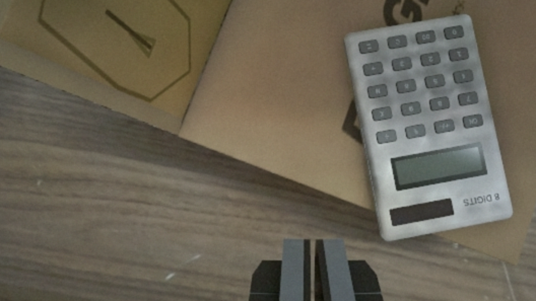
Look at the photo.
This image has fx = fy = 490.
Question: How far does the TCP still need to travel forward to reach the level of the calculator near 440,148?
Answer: 3.2 inches.

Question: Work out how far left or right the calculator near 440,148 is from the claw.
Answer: Right: 2.2 inches.

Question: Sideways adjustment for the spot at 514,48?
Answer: Right: 3.6 inches.

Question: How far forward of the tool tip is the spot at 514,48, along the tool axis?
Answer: 4.4 inches.

